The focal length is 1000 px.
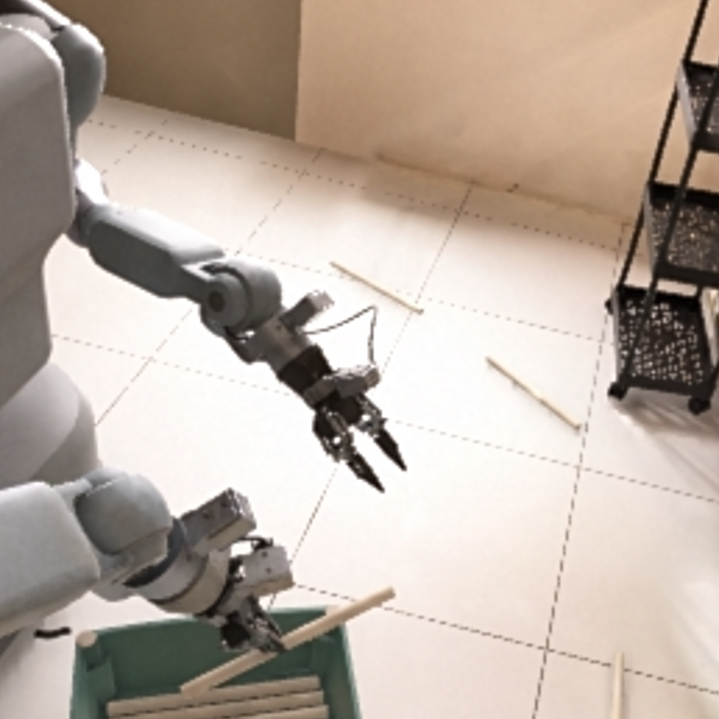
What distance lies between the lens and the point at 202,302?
1.266 m

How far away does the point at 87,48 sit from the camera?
110.2cm

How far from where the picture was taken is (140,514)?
2.927ft

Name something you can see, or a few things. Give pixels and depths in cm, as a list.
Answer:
- teal tray (104,678): 125.0 cm

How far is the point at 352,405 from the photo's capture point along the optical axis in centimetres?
128.1

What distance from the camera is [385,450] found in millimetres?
1299

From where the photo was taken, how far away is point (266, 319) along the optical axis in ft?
4.166

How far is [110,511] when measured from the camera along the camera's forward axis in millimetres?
883

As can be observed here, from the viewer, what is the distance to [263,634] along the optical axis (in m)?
1.051
